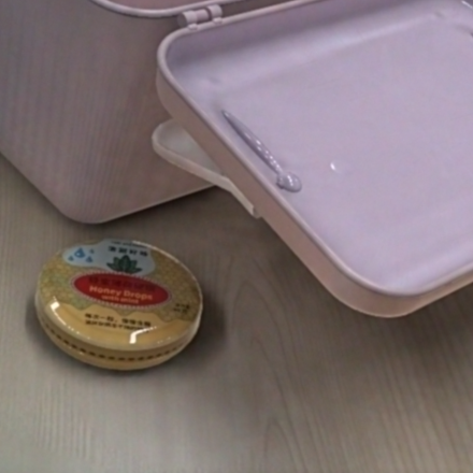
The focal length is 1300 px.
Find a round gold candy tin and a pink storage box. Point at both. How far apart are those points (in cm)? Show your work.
Round gold candy tin: at (138, 287), depth: about 56.3 cm
Pink storage box: at (375, 140), depth: about 56.1 cm
Difference across the image: about 12.1 cm
Depth difference = 56.3 - 56.1 = 0.2 cm
Total distance = sqrt(difference across the image^2 + depth difference^2) = sqrt(12.1^2 + 0.2^2) = 12.1 cm
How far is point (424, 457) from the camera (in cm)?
54.2
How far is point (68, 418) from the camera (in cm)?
52.1
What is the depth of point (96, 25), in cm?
55.7
